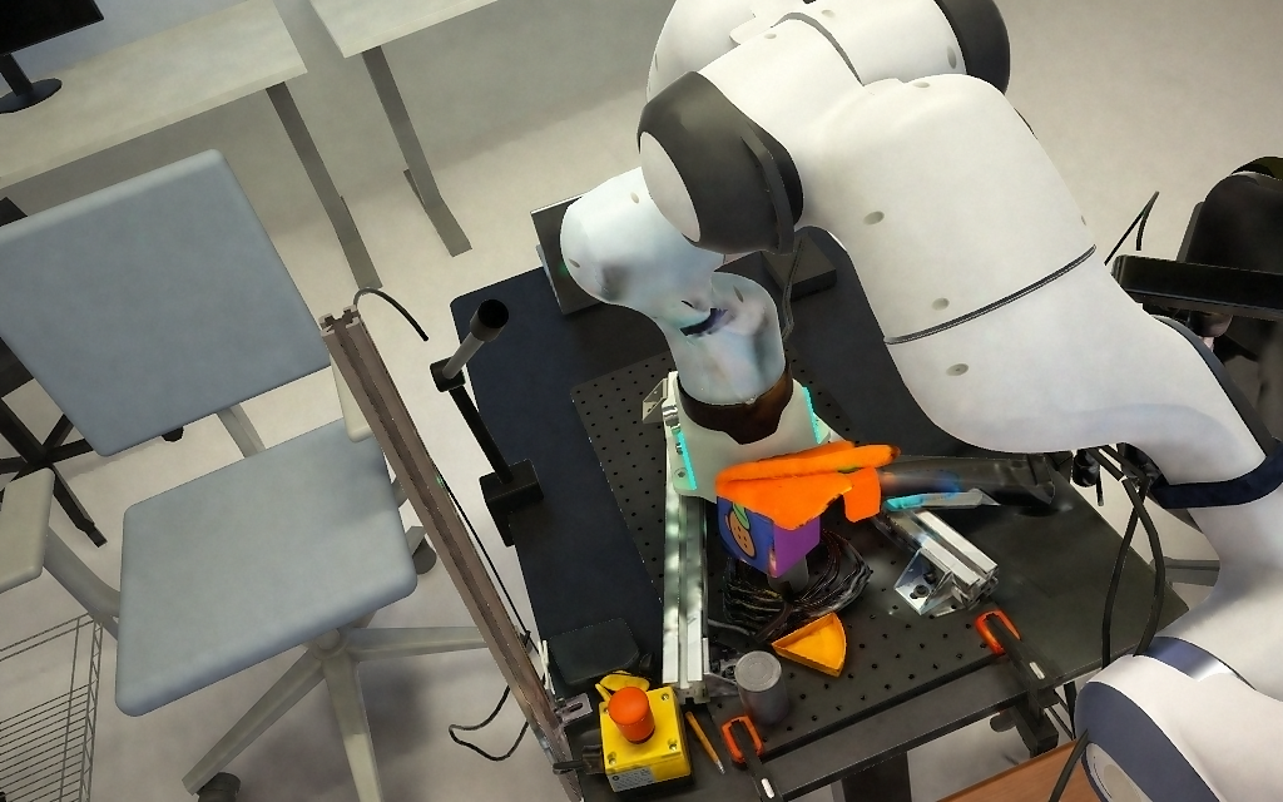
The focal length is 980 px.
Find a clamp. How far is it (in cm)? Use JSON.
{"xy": [748, 742], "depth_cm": 89.3}
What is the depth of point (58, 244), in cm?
150.1
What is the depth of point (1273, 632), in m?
0.503
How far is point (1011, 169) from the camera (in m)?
0.446
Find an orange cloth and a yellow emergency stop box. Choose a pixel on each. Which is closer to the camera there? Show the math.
Orange cloth: at (862, 495), depth ≈ 100.3 cm
Yellow emergency stop box: at (658, 744), depth ≈ 89.1 cm
Depths: 89.1 < 100.3
Closer: yellow emergency stop box
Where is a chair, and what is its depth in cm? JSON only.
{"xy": [162, 262], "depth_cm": 157.3}
